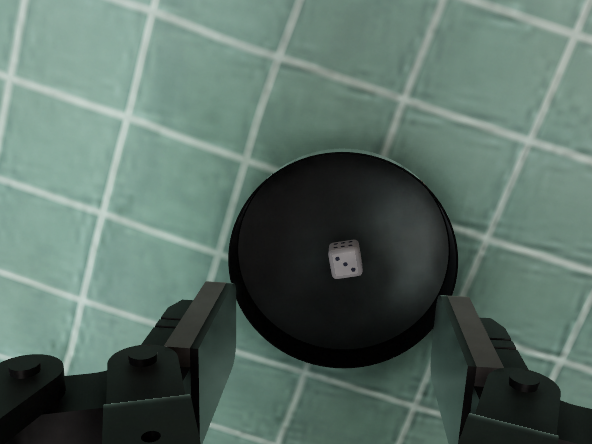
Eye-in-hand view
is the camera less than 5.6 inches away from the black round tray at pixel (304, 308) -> No
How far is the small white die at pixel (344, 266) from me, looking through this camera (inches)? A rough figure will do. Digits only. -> 9
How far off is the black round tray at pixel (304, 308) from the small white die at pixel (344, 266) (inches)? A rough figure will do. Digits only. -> 1
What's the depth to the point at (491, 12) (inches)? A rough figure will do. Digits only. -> 8
